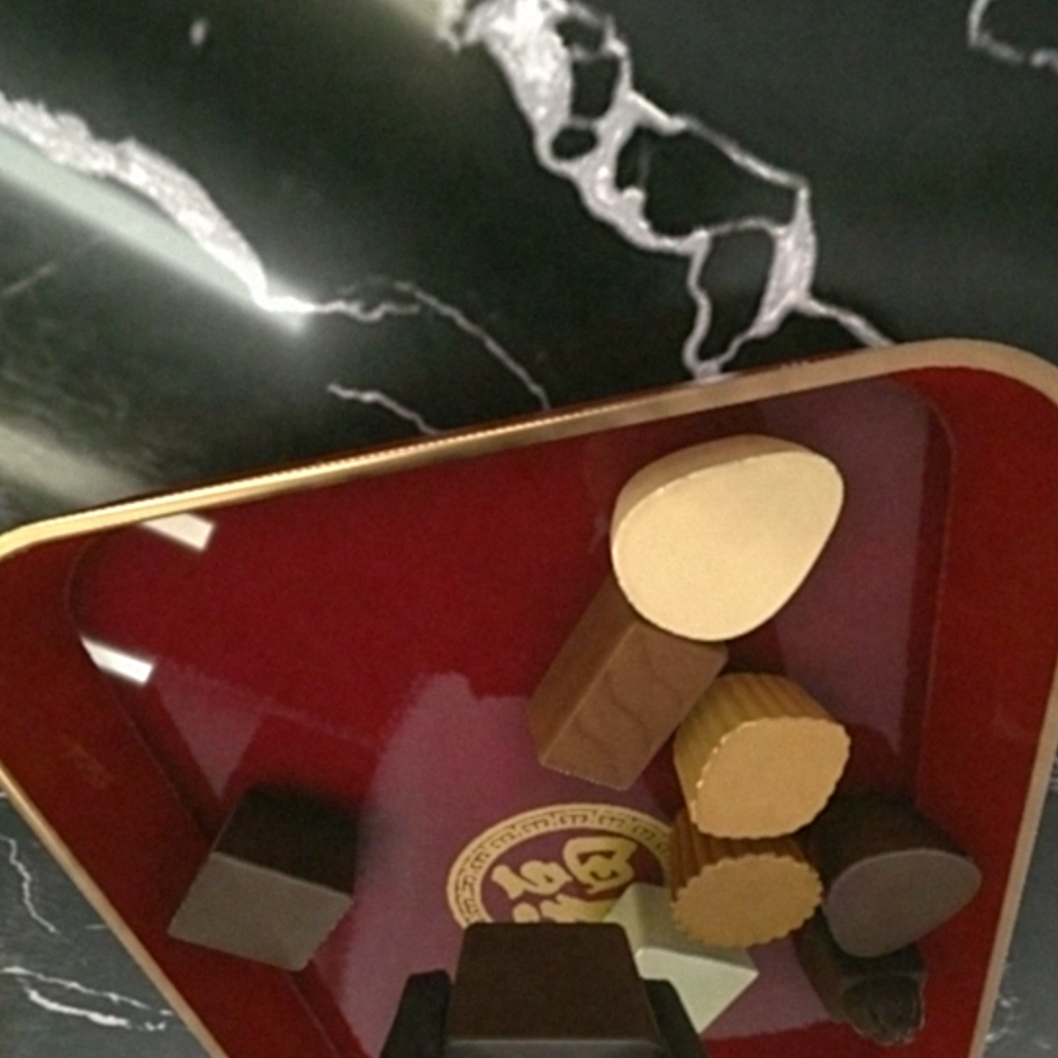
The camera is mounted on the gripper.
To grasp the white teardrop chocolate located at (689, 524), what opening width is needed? The white teardrop chocolate located at (689, 524) has a width of 2.9 cm.
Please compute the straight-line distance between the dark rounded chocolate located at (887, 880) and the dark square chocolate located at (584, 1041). The dark rounded chocolate located at (887, 880) and the dark square chocolate located at (584, 1041) are 8.0 cm apart.
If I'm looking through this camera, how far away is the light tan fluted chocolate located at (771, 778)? The distance between the lens and the light tan fluted chocolate located at (771, 778) is 11.5 cm.
